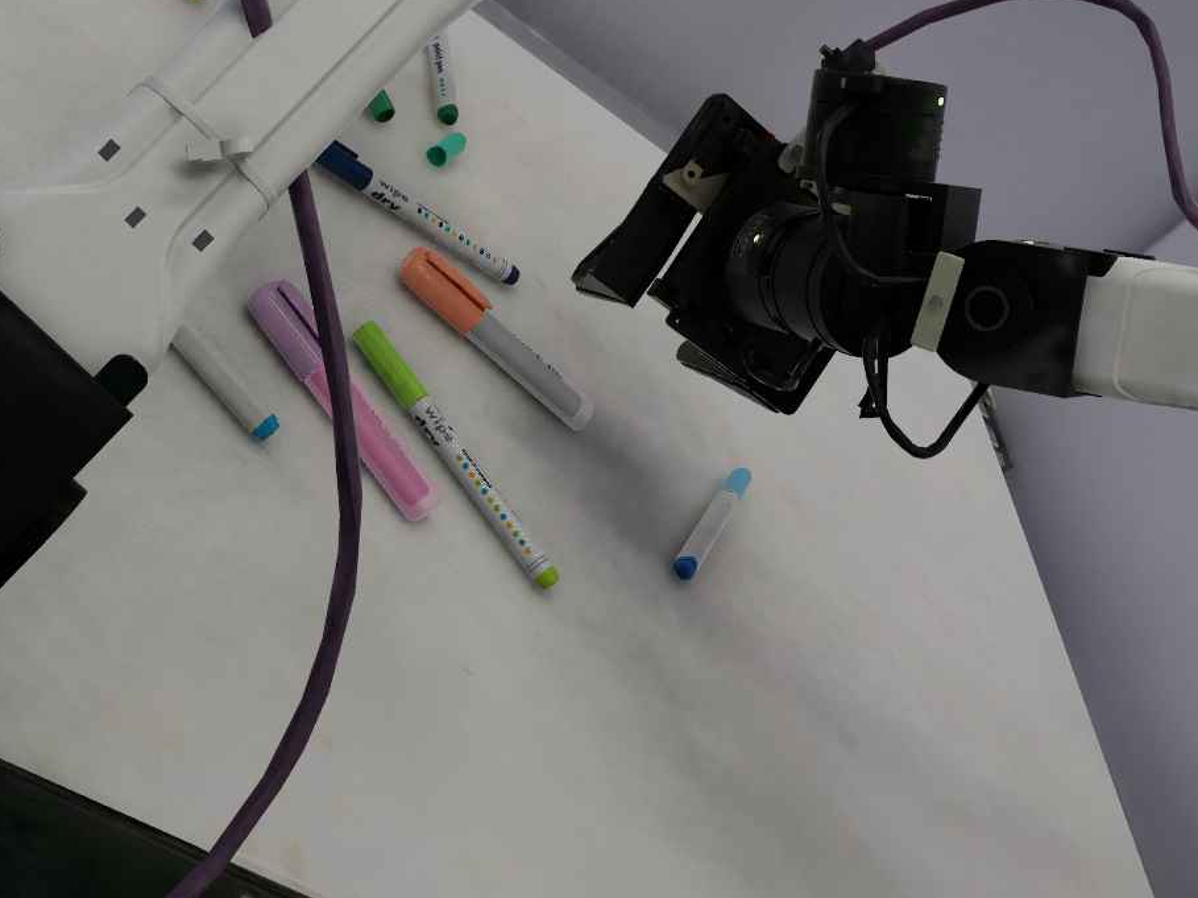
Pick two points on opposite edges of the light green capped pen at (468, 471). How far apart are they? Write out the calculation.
True size: about 10.2 cm
Endpoints: (416, 401), (552, 584)
Apparent size = sqrt((552 - 416)^2 + (584 - 401)^2) = 228 px
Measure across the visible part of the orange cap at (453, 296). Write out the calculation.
True size: about 4.7 cm
Endpoints: (407, 255), (479, 320)
Apparent size = sqrt((479 - 407)^2 + (320 - 255)^2) = 97 px
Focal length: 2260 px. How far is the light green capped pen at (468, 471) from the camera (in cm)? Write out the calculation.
Depth = focal length * true size / apparent size = 2260 * 10.2 / 228 = 101.1 cm
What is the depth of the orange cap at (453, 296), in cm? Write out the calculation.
Depth = focal length * true size / apparent size = 2260 * 4.7 / 97 = 109.5 cm
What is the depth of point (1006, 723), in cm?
128.1
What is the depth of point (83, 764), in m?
0.731
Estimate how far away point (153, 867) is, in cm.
72.5
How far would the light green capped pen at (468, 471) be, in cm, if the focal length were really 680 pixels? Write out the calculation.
Depth = focal length * true size / apparent size = 680 * 10.2 / 228 = 30.4 cm
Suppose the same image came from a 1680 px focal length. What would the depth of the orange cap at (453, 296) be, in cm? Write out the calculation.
Depth = focal length * true size / apparent size = 1680 * 4.7 / 97 = 81.4 cm
